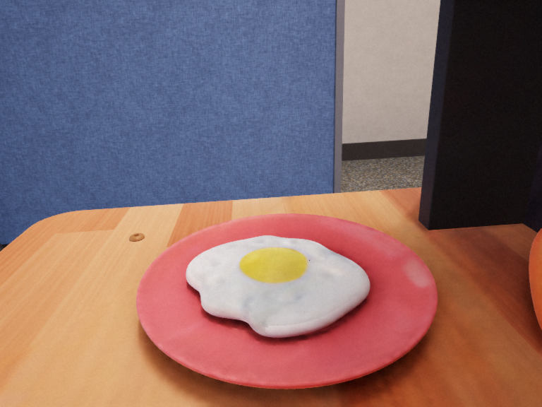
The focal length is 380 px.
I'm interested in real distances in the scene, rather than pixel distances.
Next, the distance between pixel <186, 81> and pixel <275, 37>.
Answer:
30.0cm
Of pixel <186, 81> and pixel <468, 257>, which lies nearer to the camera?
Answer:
pixel <468, 257>
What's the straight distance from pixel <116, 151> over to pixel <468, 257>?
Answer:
124.5cm
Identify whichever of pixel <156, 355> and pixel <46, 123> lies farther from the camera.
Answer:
pixel <46, 123>
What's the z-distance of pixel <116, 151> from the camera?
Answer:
124.0cm
